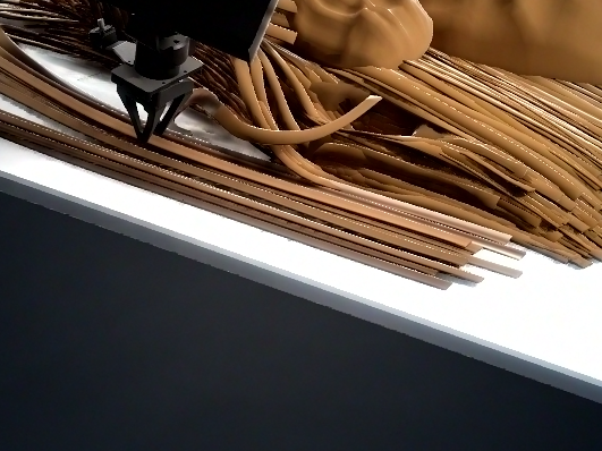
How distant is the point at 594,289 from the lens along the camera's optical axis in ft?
13.479

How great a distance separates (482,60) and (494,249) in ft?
1.491

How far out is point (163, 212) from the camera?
425.0 centimetres

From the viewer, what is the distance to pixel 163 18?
394.2cm

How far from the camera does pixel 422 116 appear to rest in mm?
4338

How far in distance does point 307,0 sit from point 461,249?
1.517 ft

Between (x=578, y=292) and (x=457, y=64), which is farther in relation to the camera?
(x=457, y=64)

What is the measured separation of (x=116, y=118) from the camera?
4.437m

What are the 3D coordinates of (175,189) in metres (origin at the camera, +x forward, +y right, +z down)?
(4.287, -0.153, -0.043)

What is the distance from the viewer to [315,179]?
14.120 ft

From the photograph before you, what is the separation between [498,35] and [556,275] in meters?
0.520

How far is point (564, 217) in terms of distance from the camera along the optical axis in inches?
165.63

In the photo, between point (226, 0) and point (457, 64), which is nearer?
point (226, 0)

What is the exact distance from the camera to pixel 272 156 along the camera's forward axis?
14.341 ft

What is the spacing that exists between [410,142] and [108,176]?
37.2 cm

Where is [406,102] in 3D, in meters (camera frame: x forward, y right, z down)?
(4.359, 0.130, -0.152)

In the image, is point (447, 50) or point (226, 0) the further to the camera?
point (447, 50)
